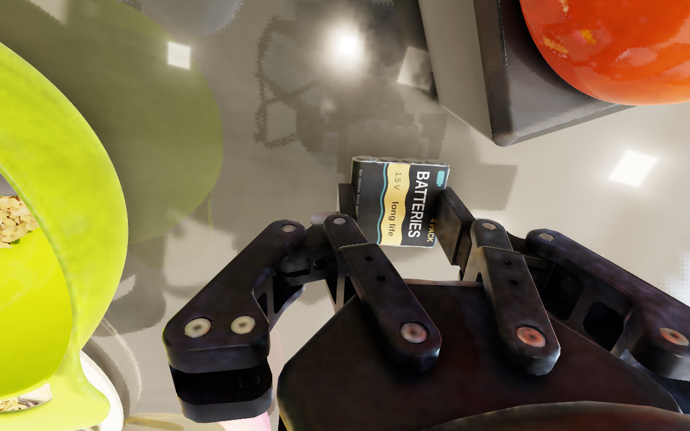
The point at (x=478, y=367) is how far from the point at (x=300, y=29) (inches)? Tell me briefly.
The estimated distance from the point at (x=478, y=367) to the point at (x=300, y=29) is 6.1 inches.
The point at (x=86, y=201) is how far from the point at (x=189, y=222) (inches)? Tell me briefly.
The estimated distance from the point at (x=86, y=201) to the point at (x=189, y=222) is 3.3 inches.
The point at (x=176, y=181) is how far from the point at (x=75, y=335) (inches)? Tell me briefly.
The estimated distance from the point at (x=176, y=181) to the point at (x=75, y=335) is 3.7 inches.
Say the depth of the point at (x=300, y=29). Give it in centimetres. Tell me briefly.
Looking through the camera, the point at (x=300, y=29) is about 15.8 centimetres away.
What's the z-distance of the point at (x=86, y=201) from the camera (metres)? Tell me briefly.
The z-distance from the camera to the point at (x=86, y=201) is 0.124 metres.
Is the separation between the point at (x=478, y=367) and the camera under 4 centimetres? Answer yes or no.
no
